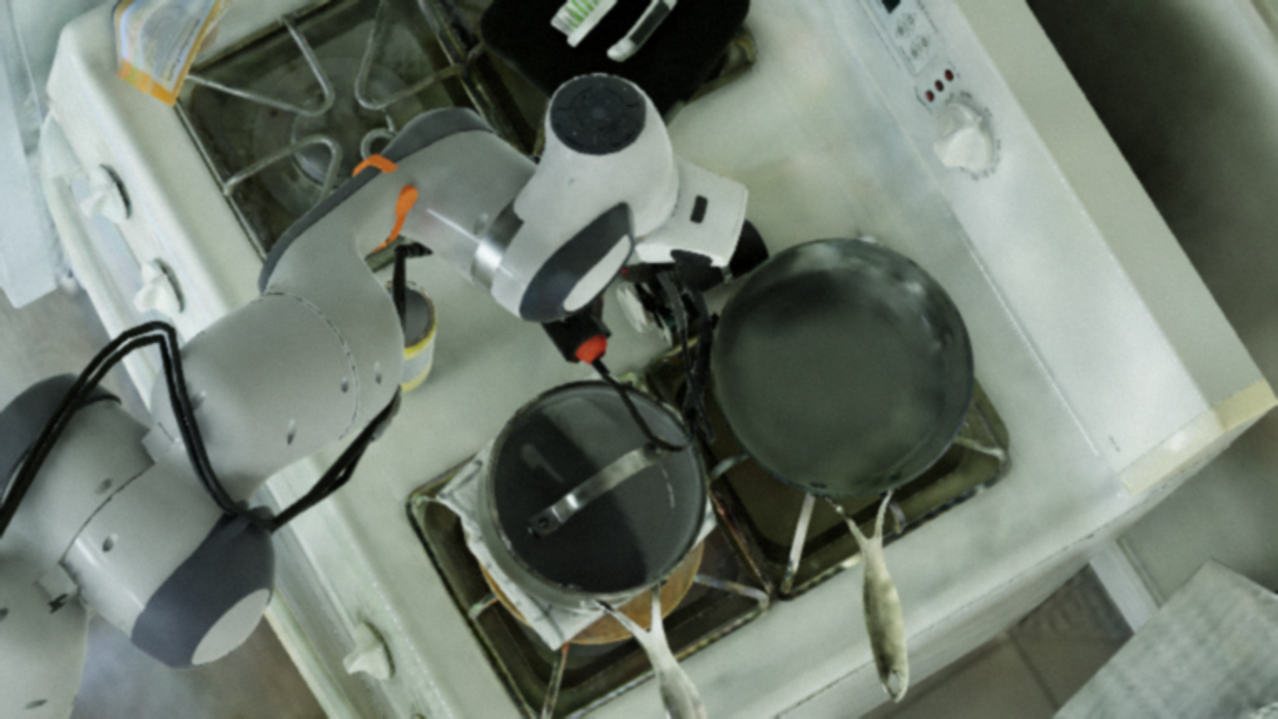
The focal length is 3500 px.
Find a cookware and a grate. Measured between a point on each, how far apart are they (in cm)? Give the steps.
Cookware: at (588, 470), depth ≈ 261.2 cm
Grate: at (272, 100), depth ≈ 277.6 cm
Difference in the image plane ≈ 38.4 cm
Depth difference = 277.6 - 261.2 = 16.4 cm
Straight-line distance = √(difference in the image plane² + depth difference²) = √(38.4² + 16.4²) = 41.8 cm
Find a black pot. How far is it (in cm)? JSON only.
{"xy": [681, 699], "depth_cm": 257.3}
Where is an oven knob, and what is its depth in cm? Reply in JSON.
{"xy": [962, 125], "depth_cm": 261.0}
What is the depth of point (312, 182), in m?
2.815
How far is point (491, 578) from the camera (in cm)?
269.2
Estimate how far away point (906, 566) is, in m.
2.775
